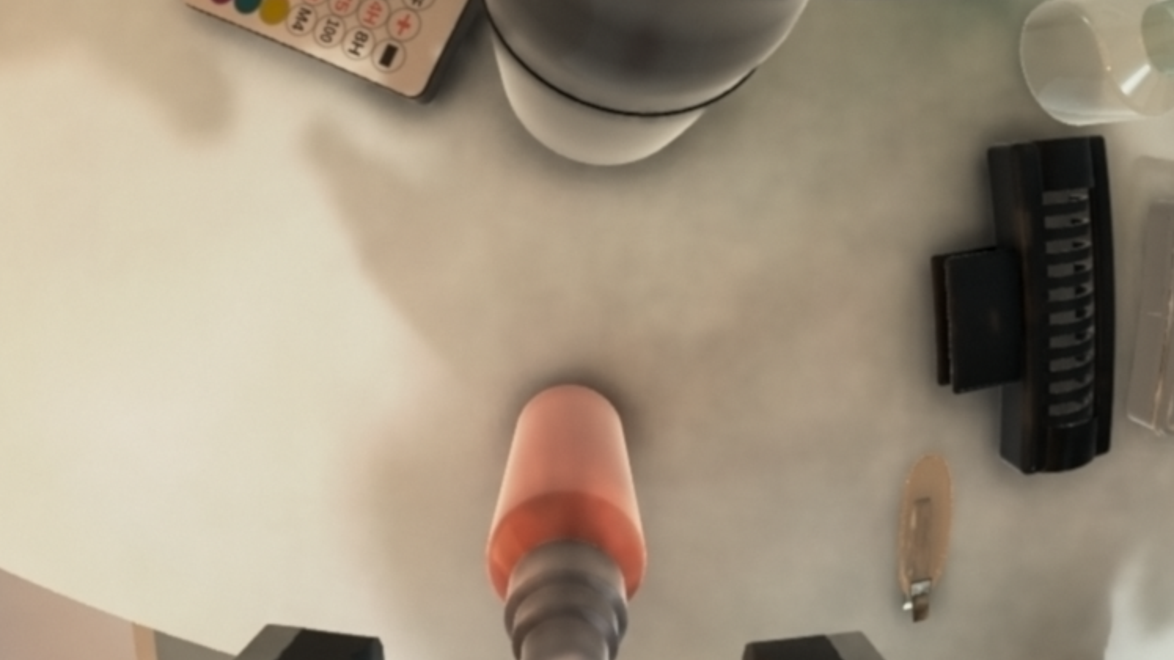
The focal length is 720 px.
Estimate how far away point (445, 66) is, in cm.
17.9
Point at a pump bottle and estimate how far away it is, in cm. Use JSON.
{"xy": [580, 484], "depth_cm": 12.5}
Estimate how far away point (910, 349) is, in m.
0.19
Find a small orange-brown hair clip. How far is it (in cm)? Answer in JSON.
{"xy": [929, 481], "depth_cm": 19.0}
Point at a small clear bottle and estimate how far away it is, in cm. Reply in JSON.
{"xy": [1127, 55], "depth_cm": 13.2}
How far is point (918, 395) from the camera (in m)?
0.19
